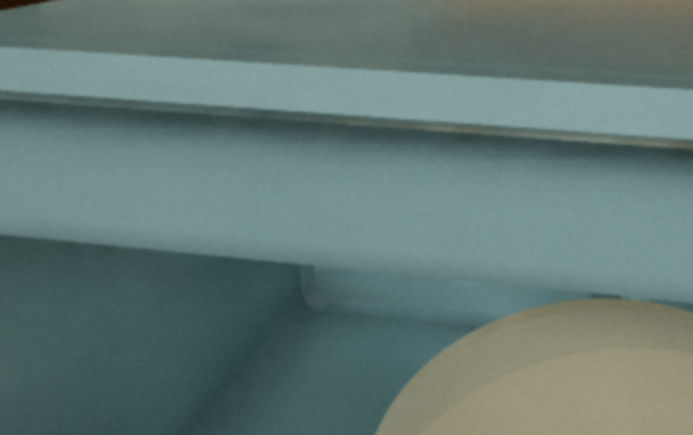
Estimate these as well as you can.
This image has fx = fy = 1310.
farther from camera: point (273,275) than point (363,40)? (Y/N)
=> Y
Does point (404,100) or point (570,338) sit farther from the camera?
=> point (570,338)
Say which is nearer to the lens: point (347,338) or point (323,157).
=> point (323,157)
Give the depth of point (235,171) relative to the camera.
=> around 61 millimetres
